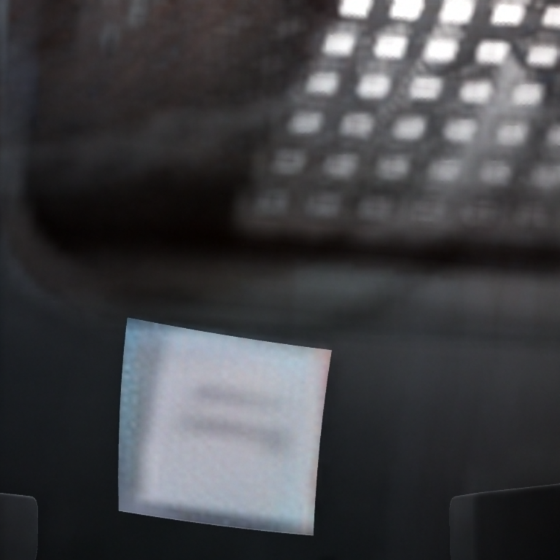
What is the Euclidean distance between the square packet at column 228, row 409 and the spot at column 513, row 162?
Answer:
Straight line: 0.093 m.
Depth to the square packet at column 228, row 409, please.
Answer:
0.156 m, roughly.
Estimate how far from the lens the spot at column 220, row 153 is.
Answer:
I'd estimate 0.159 m.
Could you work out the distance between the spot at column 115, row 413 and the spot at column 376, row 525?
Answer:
Best guess: 0.070 m.
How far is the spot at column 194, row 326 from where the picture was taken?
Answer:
Somewhere near 0.159 m.
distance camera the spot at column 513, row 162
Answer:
The camera is 0.160 m from the spot at column 513, row 162.
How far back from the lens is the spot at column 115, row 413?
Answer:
Roughly 0.158 m.
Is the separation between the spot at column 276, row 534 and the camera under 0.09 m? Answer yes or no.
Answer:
no
